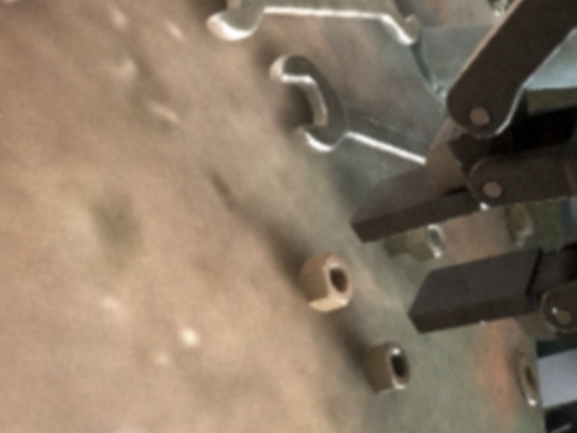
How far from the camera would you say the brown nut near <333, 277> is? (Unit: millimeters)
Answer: Roughly 241 millimeters from the viewpoint.
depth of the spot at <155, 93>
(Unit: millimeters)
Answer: Maybe 213 millimeters.
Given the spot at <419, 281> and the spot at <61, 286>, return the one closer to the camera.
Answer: the spot at <61, 286>
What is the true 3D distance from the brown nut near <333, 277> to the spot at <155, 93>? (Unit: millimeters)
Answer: It's about 73 millimeters.
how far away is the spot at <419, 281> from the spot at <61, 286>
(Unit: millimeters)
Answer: Roughly 158 millimeters.
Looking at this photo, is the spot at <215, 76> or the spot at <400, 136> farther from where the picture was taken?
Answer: My answer is the spot at <400, 136>.
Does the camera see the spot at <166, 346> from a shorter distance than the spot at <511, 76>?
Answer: No
